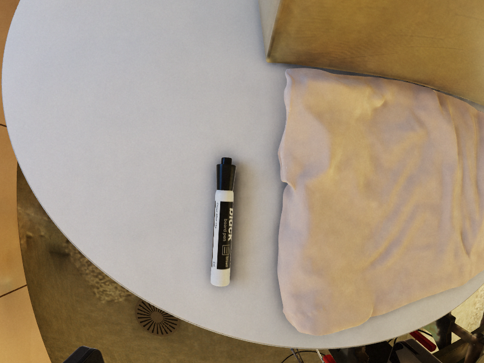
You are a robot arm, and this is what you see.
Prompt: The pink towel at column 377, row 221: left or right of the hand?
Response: Looks like right.

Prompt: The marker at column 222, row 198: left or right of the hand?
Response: Looks like left.

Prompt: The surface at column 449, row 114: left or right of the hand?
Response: Looks like right.

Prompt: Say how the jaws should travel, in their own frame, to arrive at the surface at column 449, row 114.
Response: The TCP reaches the surface at column 449, row 114 after a tool-frame translation of 28.1 cm to the right, 16.0 cm up and 15.4 cm forward.

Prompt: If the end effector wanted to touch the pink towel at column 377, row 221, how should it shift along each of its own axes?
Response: You'd move 15.1 cm to the right, 2.2 cm up and 16.9 cm forward.

